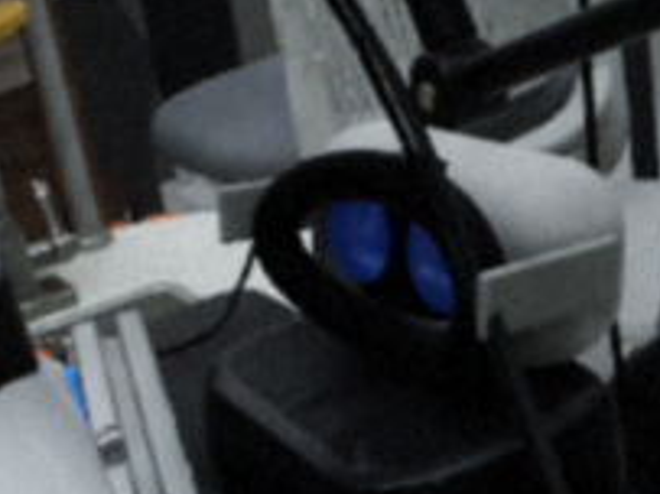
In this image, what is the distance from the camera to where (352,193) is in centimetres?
71.0

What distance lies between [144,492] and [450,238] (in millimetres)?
165

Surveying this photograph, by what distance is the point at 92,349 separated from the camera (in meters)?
0.79

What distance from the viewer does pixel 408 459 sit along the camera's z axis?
2.095ft

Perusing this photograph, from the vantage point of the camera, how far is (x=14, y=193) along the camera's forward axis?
4.835 ft

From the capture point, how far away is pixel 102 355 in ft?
2.55

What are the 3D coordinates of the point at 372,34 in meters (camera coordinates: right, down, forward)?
(0.017, -0.088, 0.676)

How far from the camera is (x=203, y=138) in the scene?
2029mm

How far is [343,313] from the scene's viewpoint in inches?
28.78

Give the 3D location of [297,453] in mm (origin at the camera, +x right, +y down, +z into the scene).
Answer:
(-13, 86, 665)

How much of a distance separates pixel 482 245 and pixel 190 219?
2.974 feet

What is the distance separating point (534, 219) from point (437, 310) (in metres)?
0.07

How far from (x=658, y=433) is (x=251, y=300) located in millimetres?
786

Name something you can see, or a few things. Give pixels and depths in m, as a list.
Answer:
- headset (534, 242): 0.653 m

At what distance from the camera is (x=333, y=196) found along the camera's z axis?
722mm
